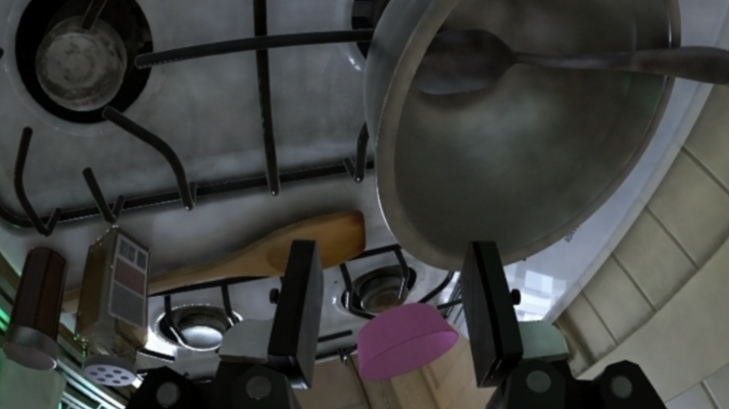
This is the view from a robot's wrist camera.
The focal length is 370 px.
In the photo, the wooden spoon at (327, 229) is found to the left of the gripper.
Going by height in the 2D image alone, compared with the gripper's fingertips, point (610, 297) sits lower.
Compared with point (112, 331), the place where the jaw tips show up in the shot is higher.
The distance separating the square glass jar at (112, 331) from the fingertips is 19 cm.
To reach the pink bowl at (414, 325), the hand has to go right.
